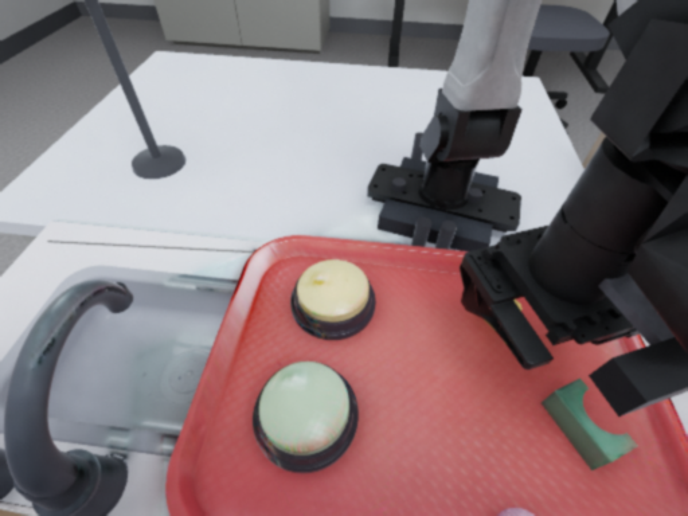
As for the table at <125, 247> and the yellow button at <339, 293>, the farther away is the table.
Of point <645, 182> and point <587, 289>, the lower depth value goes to point <645, 182>.
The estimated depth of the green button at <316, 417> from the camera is 11.4 inches.
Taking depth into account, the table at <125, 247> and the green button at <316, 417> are 12.8 inches apart.
